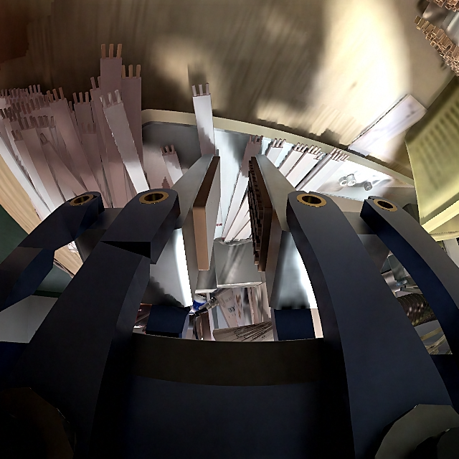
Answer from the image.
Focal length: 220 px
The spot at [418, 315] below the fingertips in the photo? yes
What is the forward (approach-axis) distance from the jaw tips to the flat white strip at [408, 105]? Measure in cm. 1.6
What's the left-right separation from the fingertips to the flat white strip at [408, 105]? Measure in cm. right: 10.0
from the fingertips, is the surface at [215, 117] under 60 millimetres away yes
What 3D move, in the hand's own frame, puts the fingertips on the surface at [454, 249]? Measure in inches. right: 8.0 / down: 2.0 / forward: 0.4
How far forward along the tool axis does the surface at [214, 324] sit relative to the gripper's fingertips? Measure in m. 0.167
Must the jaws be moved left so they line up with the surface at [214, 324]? yes
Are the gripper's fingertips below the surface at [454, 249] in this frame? no
